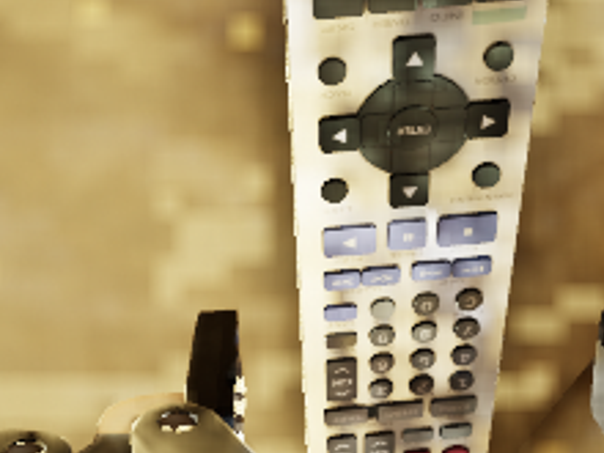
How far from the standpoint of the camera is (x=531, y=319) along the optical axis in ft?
0.80

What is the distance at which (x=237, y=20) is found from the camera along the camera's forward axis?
0.617 feet

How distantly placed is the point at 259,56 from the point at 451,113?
41mm

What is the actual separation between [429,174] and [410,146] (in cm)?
1.0

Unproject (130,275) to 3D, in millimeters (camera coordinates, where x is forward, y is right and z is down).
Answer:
(224, -41, 12)

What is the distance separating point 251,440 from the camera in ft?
0.86

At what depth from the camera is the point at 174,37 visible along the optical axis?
189mm

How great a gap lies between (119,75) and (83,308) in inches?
2.56

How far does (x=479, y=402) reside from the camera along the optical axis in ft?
0.79

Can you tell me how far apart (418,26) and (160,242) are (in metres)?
0.08

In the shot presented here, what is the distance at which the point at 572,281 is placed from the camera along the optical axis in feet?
0.78

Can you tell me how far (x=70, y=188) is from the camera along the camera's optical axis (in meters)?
0.21

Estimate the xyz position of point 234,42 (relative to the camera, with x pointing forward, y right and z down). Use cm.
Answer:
(19.1, -1.4, -3.8)

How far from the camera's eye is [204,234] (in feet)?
0.72

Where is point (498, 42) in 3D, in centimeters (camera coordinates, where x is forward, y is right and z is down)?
(17.8, 3.7, -3.5)

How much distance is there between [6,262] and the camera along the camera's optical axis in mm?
219
